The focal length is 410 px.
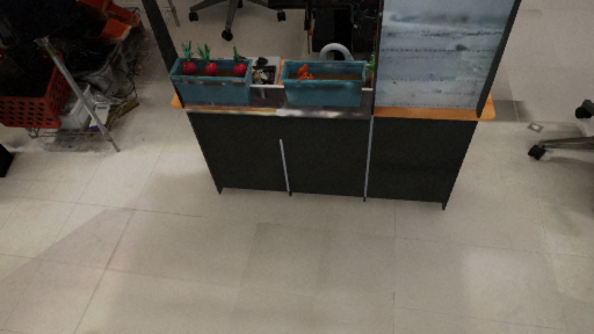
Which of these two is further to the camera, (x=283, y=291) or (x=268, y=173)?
(x=268, y=173)

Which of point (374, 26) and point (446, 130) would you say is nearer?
point (446, 130)

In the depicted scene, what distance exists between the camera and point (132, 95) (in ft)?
7.978

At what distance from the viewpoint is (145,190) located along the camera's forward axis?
1.971m

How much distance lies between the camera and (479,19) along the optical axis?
1.087 metres

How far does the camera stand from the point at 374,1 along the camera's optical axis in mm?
1281

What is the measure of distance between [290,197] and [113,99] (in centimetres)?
111.5

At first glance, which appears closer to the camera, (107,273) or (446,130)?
(446,130)

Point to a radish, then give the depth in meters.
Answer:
(214, 70), 1.323 meters

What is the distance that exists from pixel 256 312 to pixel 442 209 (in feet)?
2.946

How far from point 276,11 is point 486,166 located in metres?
1.816

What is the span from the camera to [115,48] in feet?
7.145

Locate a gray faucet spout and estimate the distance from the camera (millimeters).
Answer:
(328, 48), 1266 millimeters

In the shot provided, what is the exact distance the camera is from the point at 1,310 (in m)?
1.644

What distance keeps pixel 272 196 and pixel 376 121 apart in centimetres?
68.9

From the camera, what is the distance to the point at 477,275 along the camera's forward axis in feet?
5.184

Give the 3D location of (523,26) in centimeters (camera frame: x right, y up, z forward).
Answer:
(143.1, 88.9, 255.9)

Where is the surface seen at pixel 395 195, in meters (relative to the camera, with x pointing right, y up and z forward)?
(0.419, -0.122, 1.735)

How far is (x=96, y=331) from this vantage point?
5.120 ft

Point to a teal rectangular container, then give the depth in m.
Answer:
[330, 89], 1.268 m
